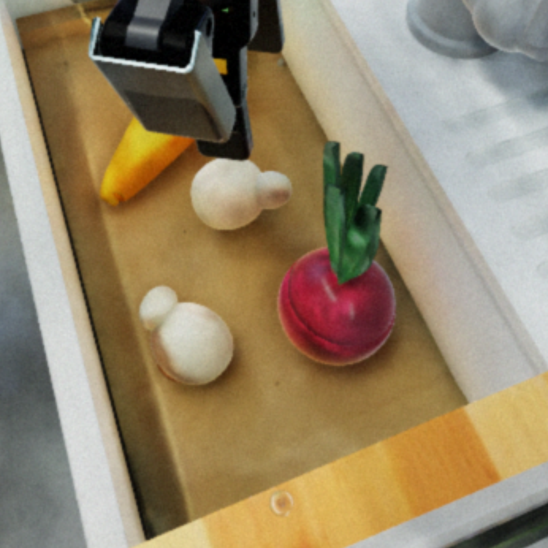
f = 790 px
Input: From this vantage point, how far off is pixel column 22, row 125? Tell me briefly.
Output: Close to 34.2 centimeters.
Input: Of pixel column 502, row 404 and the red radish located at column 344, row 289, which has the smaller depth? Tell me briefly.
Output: Pixel column 502, row 404 sits closer.
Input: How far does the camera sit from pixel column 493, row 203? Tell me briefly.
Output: Maybe 30.8 centimeters.
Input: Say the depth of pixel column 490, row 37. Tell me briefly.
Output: Maybe 29.7 centimeters.
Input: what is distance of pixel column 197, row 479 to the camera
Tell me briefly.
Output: I'd say 35.2 centimeters.
